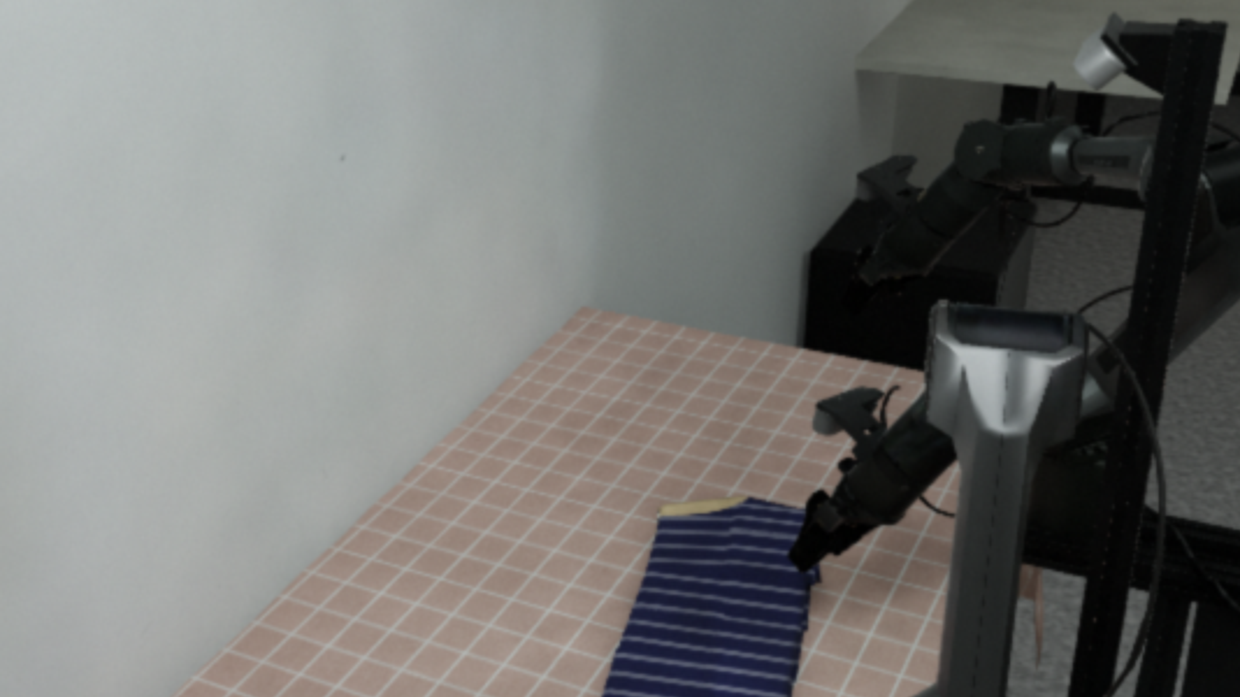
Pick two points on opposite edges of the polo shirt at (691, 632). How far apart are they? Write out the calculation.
Real size ≈ 15.4 cm
Edge pixels: (628, 620), (800, 655)
Size in pixels = √((800 - 628)² + (655 - 620)²) = 176 px
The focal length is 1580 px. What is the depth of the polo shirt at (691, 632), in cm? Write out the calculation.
Depth = focal length · real size / size in pixels = 1580 · 15.4 / 176 = 138.2 cm
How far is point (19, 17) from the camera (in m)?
1.068
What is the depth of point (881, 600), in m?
1.459
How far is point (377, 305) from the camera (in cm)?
159.0
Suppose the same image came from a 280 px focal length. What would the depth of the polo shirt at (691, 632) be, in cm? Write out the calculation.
Depth = focal length · real size / size in pixels = 280 · 15.4 / 176 = 24.5 cm
